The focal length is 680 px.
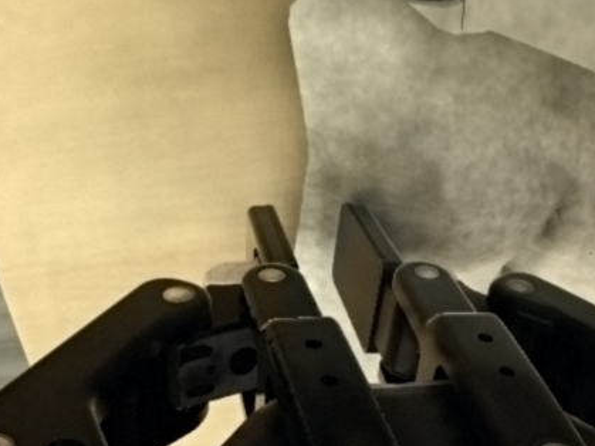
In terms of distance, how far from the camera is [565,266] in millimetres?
177

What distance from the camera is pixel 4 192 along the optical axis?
0.178 meters

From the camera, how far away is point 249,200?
194 mm

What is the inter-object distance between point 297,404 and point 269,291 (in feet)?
0.120

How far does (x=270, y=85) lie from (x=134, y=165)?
4.3 centimetres

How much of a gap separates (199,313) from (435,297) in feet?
0.139

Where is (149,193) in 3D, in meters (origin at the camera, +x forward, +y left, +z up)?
(0.187, 0.041, 0.008)

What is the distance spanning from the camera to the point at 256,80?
0.176 metres

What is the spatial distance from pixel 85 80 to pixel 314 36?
0.062 m

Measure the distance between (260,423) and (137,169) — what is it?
0.110 m

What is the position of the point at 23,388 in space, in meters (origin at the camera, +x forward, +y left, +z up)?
(0.089, 0.039, -0.023)

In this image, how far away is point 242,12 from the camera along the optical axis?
16.6cm

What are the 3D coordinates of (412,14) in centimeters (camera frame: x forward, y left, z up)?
(14.1, -2.5, 4.4)

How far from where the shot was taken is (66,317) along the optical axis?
203 millimetres

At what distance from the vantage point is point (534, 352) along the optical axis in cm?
13.7

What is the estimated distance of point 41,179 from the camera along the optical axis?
179 millimetres

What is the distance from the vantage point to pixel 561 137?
151 millimetres

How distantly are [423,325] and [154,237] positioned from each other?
0.338 feet
